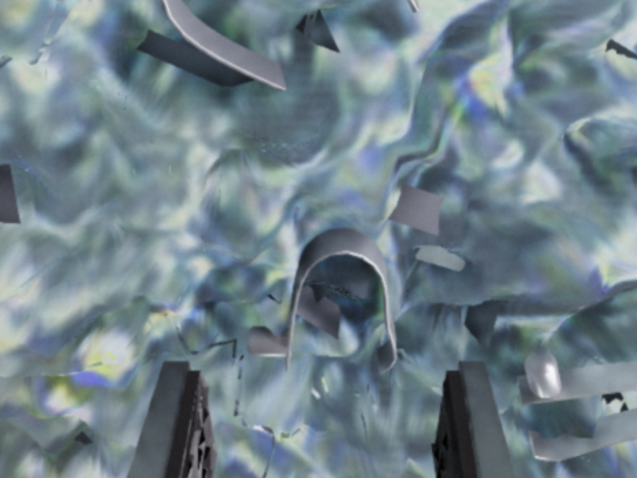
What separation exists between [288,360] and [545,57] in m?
0.07

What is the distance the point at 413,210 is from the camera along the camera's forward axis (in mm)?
128

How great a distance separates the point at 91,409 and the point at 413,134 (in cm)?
8.7

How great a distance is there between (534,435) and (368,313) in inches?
1.82

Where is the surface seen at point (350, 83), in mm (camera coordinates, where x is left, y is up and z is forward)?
(-5, 23, 105)

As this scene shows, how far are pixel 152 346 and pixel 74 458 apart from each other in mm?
36

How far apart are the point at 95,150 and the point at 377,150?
4.5 cm

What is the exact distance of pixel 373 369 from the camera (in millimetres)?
157

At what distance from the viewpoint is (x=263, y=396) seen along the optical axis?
0.477 ft

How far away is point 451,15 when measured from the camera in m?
0.10

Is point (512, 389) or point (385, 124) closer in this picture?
point (385, 124)

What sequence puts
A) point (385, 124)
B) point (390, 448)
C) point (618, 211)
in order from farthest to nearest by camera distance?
point (390, 448)
point (618, 211)
point (385, 124)

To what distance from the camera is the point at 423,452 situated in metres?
0.15

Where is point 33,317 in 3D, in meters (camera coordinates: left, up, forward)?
(0.047, -0.013, 0.121)

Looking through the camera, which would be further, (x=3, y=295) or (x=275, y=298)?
(x=275, y=298)

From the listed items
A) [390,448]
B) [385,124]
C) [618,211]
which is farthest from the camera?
[390,448]

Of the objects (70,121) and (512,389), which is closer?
(70,121)

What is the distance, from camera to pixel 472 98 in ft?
0.41

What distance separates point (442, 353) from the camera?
0.15m

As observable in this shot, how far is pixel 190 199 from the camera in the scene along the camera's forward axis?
0.12m

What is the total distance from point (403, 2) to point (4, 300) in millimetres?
79

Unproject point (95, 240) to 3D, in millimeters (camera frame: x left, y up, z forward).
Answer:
(39, 0, 125)

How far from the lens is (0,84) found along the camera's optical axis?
10.2cm
